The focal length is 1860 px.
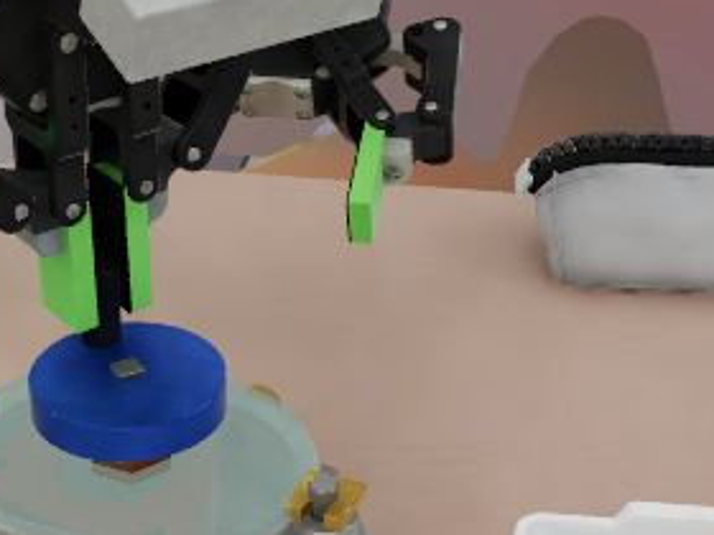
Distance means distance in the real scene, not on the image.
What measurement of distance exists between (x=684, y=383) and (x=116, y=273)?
0.49 meters

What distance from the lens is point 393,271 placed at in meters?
1.12

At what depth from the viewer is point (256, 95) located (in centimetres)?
74.5

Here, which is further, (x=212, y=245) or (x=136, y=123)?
(x=212, y=245)

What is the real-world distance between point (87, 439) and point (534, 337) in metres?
0.52

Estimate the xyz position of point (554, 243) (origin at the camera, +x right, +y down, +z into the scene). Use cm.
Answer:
(11.5, -1.4, 109.5)

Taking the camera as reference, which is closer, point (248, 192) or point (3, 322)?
point (3, 322)

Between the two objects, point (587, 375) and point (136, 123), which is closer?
point (136, 123)

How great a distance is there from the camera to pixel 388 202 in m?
1.20

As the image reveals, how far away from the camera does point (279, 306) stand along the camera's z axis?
3.546 feet

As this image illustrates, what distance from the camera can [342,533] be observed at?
0.58m

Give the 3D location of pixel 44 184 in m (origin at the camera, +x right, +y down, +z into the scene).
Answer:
(-0.096, -0.026, 0.569)

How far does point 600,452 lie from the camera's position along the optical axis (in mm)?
959

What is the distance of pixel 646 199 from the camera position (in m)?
1.08

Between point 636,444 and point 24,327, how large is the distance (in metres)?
0.35

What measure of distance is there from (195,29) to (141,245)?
0.16 metres

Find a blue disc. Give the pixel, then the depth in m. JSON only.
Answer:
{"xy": [144, 431], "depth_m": 0.572}

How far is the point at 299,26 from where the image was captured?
469mm
